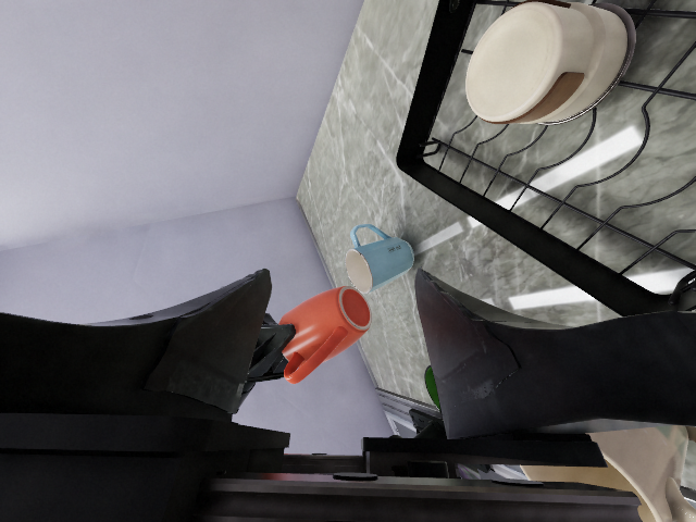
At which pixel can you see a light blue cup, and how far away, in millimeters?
[362, 269], 484 millimeters

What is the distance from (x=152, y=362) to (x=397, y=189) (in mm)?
437

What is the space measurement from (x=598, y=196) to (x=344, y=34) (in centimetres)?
44.5

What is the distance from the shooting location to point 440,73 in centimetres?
27.7

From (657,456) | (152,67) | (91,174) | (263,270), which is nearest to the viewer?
(263,270)

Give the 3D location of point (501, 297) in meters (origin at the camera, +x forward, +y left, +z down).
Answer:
(0.345, -0.212, 0.050)

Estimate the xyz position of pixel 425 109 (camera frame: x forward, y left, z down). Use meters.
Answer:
(0.299, -0.093, -0.181)

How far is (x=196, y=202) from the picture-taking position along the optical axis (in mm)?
726

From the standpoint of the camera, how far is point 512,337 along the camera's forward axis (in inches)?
2.54

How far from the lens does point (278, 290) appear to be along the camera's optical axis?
801mm

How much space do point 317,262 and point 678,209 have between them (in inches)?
30.28

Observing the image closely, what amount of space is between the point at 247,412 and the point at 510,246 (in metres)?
0.736

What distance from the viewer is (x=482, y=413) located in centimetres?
7.9

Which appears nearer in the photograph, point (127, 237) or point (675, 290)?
point (675, 290)

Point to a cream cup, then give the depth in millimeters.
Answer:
[550, 72], 152 millimeters

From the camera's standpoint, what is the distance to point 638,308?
0.637 ft

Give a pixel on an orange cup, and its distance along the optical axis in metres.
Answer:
(315, 338), 0.281 metres

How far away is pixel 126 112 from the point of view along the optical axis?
0.412 meters

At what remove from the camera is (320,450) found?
70.9cm

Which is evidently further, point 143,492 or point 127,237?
point 127,237

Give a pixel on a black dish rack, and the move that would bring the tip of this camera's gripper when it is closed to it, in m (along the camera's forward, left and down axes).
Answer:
(411, 141), offset (0.183, -0.086, -0.158)
